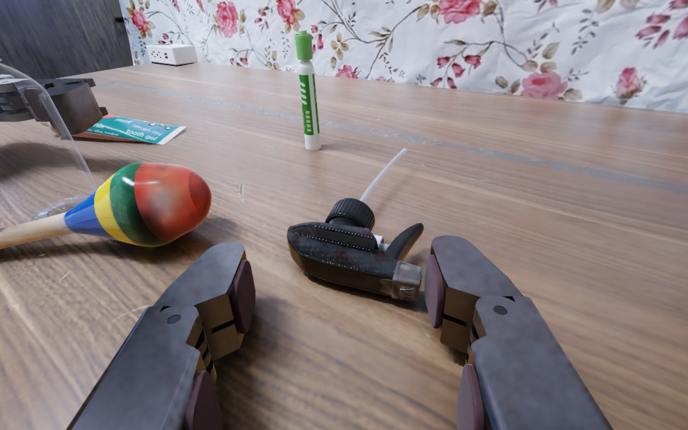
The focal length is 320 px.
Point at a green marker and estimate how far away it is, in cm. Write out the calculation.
Position in the image: (310, 81)
Edge pixels: (305, 59), (313, 150)
Apparent size = √((313 − 305)² + (150 − 59)²) = 91 px
Actual size ≈ 9.5 cm
Depth = focal length × actual size / apparent size = 320 × 9.5 / 91 = 33.4 cm
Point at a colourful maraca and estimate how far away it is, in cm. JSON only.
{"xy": [174, 203], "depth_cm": 21.2}
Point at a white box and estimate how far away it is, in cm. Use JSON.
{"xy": [184, 55], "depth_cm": 91.9}
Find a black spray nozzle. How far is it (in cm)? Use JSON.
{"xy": [373, 262], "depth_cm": 18.4}
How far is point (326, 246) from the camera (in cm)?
19.7
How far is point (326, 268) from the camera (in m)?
0.189
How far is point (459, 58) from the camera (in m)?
0.568
